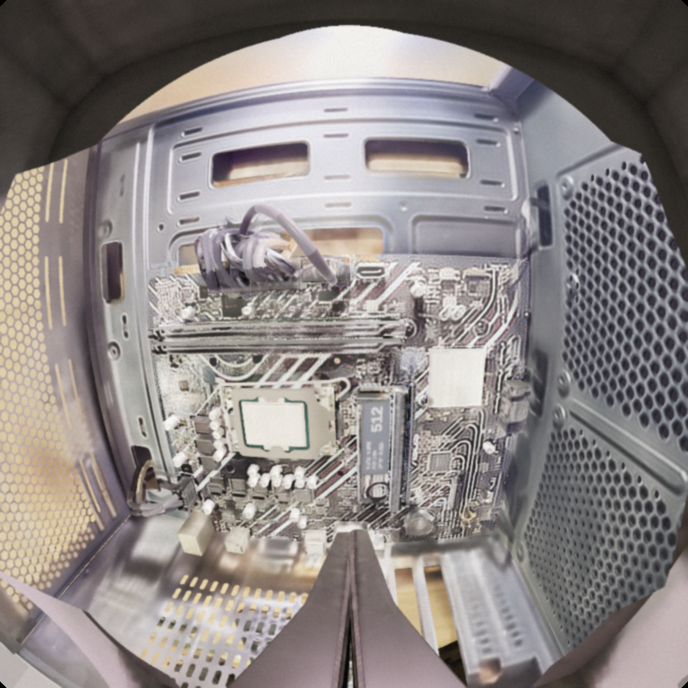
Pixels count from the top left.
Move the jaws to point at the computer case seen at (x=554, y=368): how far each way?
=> 12 centimeters right, 2 centimeters up
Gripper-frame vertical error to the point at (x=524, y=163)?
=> 14 centimeters up
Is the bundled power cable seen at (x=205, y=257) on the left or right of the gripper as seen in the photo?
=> left
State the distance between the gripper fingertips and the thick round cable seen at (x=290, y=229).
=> 12 centimeters
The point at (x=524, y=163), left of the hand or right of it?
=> right
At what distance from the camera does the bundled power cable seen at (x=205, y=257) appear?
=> 15 centimeters
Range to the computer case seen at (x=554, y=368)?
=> 16 centimeters
